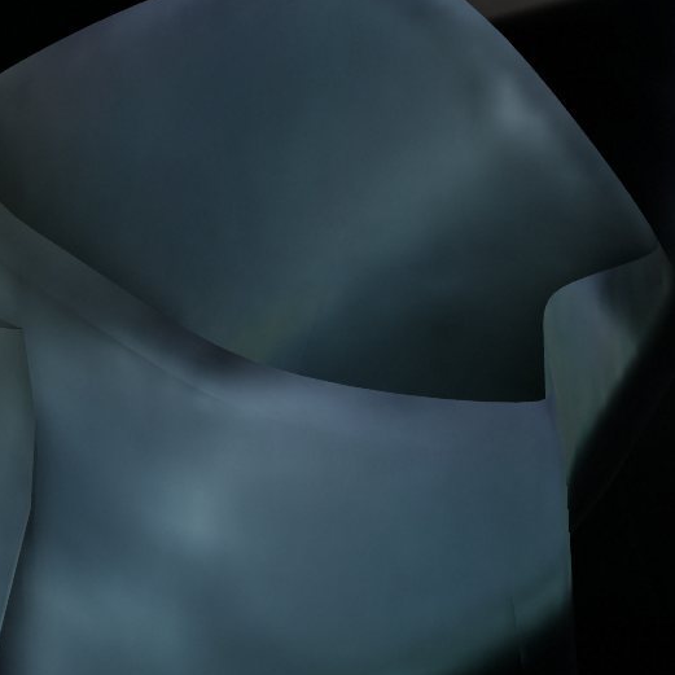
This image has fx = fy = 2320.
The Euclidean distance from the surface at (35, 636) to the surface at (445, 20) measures 160 millimeters.
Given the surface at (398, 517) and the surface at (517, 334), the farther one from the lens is the surface at (517, 334).
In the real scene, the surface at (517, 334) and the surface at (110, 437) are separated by 190 millimeters, point to point.
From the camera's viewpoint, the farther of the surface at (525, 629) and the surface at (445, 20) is the surface at (445, 20).
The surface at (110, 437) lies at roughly 315 millimeters from the camera.
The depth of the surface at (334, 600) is 317 millimeters.
